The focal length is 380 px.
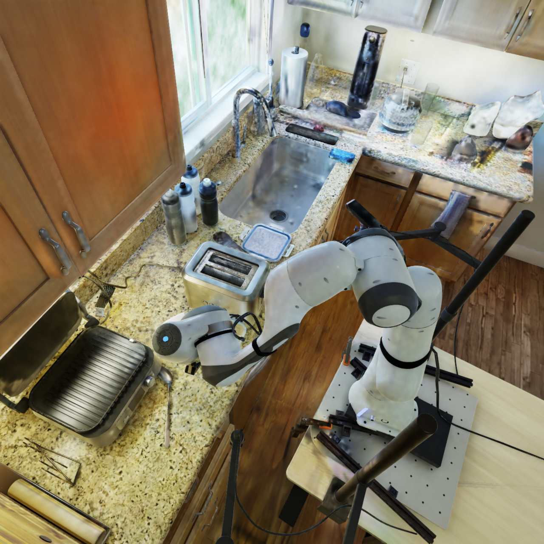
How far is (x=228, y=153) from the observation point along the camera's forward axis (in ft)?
6.46

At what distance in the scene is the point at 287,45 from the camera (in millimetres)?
2259

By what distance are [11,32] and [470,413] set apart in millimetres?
1501

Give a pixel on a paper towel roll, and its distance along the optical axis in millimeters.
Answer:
(295,90), 2160 millimeters

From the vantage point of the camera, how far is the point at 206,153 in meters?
1.79

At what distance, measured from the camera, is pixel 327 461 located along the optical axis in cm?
115.4

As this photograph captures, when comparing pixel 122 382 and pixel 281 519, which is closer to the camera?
pixel 122 382

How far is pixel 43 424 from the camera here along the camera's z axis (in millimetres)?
1089

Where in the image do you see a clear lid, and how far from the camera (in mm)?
[256,245], 1570 mm

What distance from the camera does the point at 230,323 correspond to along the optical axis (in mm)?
864

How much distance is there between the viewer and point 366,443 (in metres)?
1.19

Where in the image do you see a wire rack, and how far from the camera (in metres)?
[35, 444], 0.947 metres

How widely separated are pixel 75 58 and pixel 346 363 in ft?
3.78

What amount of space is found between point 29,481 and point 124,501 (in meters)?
0.25

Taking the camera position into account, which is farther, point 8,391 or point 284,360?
point 284,360

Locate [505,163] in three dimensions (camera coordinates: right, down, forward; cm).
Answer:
(127.9, -59.2, 206.4)

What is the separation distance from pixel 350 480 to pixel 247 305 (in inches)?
21.90

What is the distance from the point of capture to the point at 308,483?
1113 mm

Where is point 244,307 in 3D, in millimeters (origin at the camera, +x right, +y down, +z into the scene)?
(-89, 113, 1202)

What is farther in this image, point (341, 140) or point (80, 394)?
point (341, 140)
